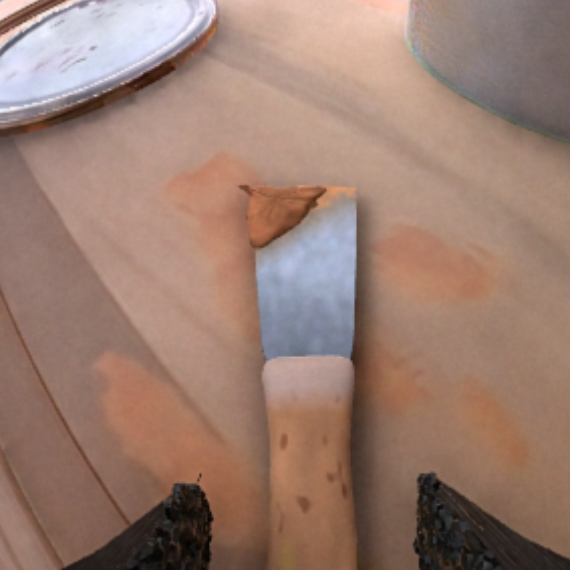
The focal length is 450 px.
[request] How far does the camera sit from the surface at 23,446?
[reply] The depth is 5 inches.
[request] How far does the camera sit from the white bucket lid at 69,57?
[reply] The depth is 9 inches.
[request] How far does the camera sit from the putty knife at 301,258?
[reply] The depth is 6 inches.
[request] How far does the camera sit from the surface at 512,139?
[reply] The depth is 7 inches.
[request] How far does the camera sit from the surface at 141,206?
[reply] The depth is 7 inches.
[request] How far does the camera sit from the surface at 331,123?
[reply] The depth is 7 inches.
